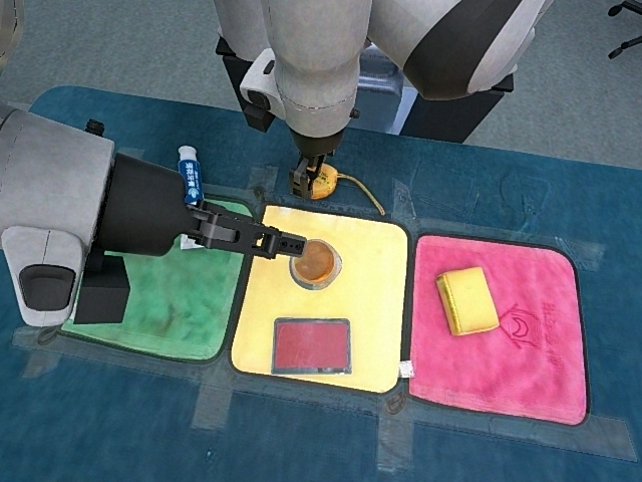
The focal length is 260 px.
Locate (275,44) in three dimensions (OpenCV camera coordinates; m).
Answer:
(-0.037, -0.160, 0.208)

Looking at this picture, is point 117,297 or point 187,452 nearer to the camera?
point 117,297

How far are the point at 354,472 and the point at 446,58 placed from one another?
0.52 meters

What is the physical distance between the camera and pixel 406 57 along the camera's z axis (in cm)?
21.7

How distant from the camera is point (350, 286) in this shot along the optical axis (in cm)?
45.0

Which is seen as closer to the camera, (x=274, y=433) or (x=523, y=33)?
(x=523, y=33)

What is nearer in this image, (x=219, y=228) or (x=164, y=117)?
(x=219, y=228)

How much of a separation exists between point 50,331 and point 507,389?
0.76 metres

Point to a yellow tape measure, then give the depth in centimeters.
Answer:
(325, 183), 47.5 centimeters

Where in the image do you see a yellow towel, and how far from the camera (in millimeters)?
(366, 241), 472 millimeters

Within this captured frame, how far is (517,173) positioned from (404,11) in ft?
1.52

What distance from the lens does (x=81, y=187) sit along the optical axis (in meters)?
0.15

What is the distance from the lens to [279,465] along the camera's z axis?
1.265 ft

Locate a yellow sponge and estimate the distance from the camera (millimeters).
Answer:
(465,301), 412 millimeters

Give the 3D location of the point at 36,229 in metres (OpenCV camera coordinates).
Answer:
(-0.163, -0.007, 0.146)

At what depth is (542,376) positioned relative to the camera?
417 millimetres

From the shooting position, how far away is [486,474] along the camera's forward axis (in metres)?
0.39

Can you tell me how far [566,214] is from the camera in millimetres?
494

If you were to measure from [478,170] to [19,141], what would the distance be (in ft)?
2.03

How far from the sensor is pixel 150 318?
43.3 centimetres
